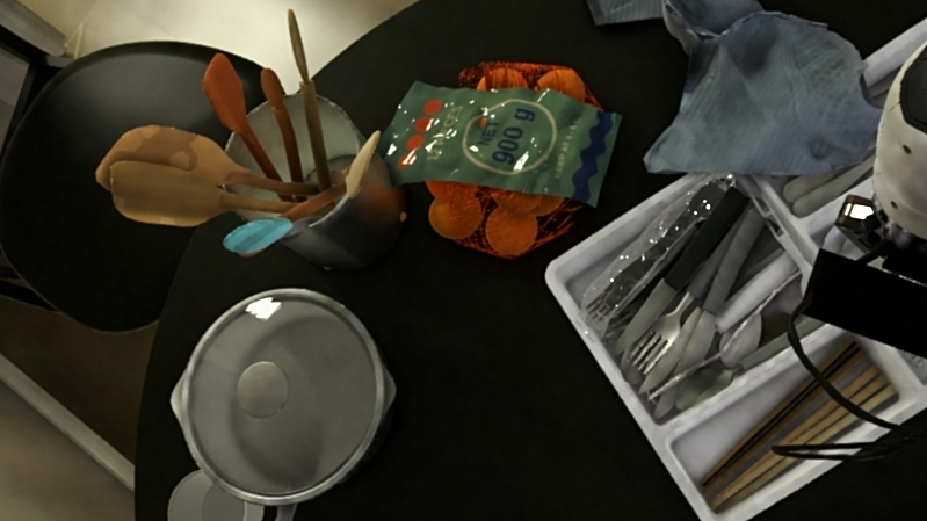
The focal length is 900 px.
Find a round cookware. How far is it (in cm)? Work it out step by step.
Position in the image: (273, 371)
Edge pixels: (206, 473), (359, 320)
Apparent size = √((359 - 206)² + (473 - 320)²) = 216 px
True size ≈ 20.1 cm
Distance = focal length · true size / apparent size = 900 · 20.1 / 216 = 83.8 cm
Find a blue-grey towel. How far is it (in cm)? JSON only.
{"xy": [753, 96], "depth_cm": 84.3}
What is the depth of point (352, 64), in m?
1.01
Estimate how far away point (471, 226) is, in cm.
88.2
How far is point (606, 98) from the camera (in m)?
0.94
